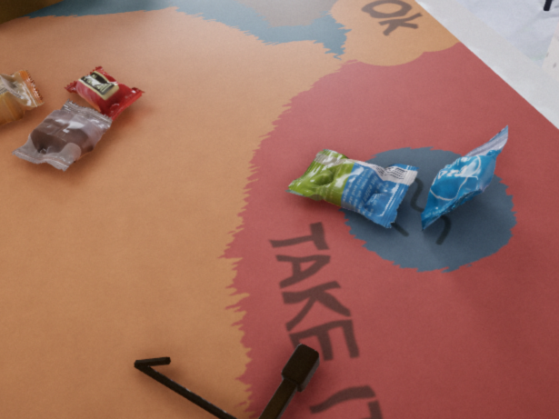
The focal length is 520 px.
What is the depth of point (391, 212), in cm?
26.2
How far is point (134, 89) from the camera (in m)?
0.344
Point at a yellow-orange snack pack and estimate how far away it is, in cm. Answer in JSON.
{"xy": [2, 100], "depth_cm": 33.1}
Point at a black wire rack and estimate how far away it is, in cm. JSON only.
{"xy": [297, 377], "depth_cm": 19.6}
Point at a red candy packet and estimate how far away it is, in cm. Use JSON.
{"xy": [91, 87], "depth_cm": 34.0}
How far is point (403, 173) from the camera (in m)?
0.277
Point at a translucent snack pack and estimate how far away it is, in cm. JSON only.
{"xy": [64, 144], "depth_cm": 30.0}
